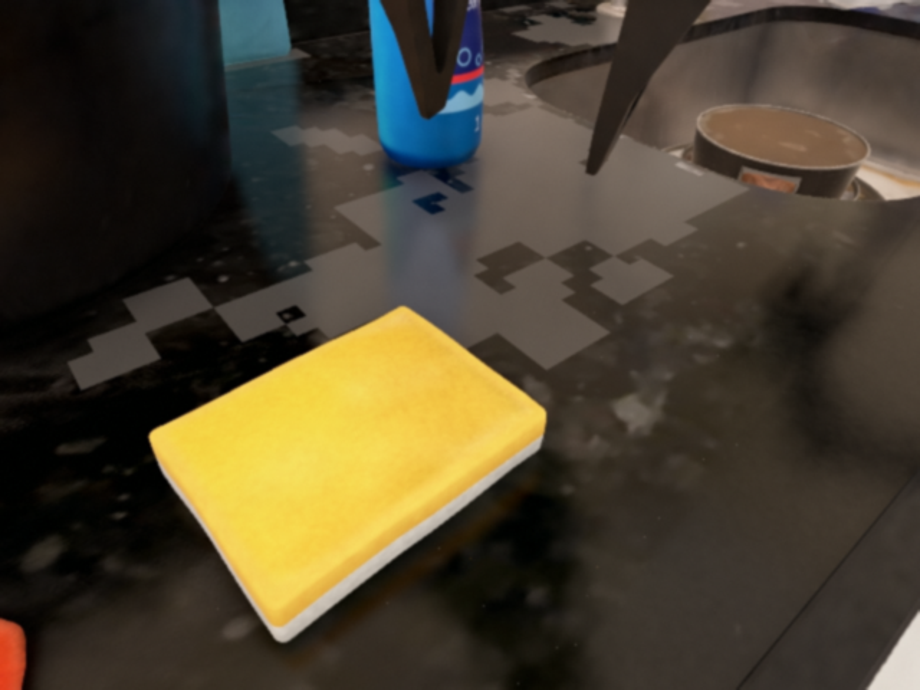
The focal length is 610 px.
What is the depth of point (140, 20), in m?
0.234
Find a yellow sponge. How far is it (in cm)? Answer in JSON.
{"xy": [362, 434], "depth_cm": 19.5}
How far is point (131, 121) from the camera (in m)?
0.245
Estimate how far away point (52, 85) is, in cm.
21.1
